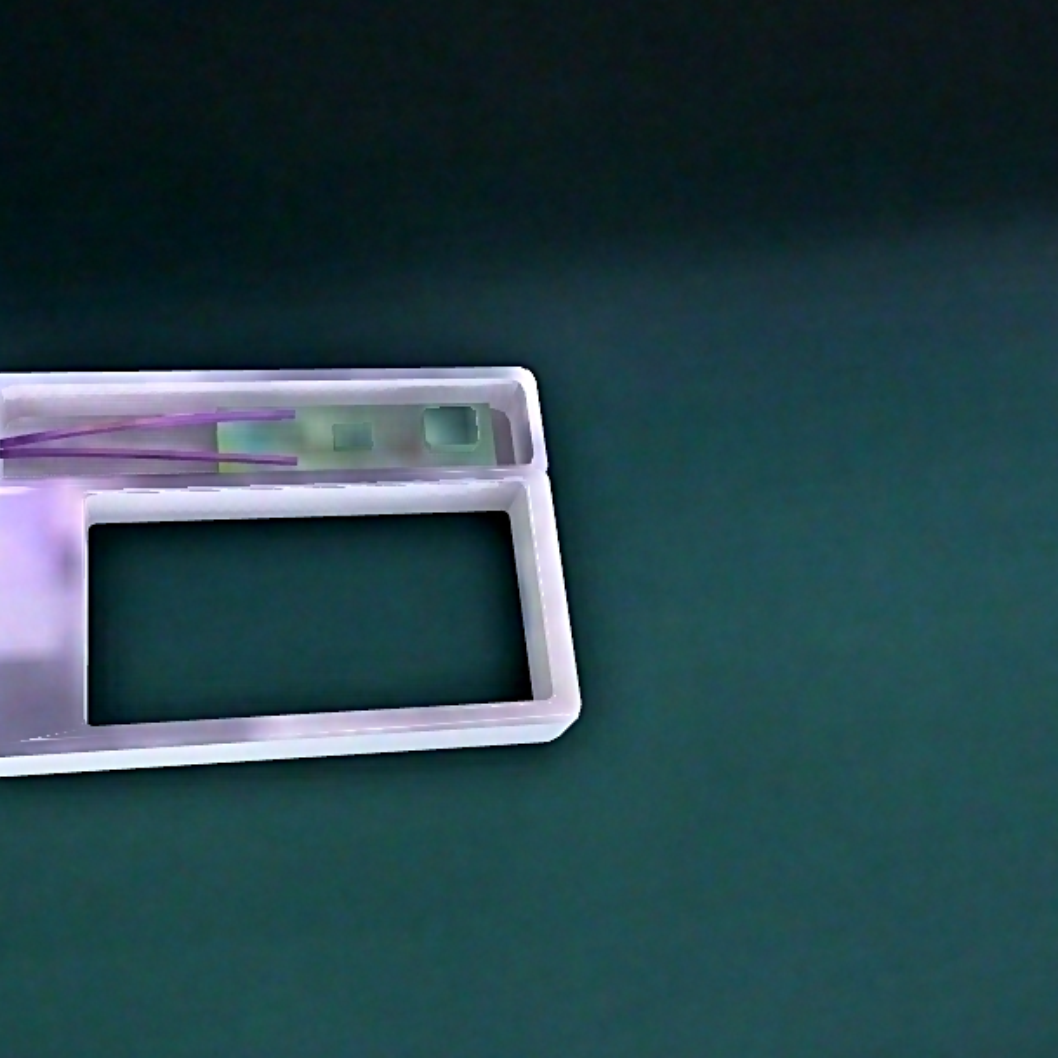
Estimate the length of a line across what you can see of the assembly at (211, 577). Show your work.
Physical span ≈ 6.0 cm
Opposite edges: (198, 370), (223, 762)
Span in pixels = √((223 - 198)² + (762 - 370)²) = 393 px
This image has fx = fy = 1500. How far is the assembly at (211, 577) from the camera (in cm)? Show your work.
Depth = focal length · physical span / span in pixels = 1500 · 6.0 / 393 = 22.9 cm
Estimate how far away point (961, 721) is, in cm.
24.4
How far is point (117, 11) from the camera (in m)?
0.278
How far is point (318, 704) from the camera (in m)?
0.227
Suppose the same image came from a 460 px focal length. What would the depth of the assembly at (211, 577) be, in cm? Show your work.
Depth = focal length · physical span / span in pixels = 460 · 6.0 / 393 = 7.0 cm
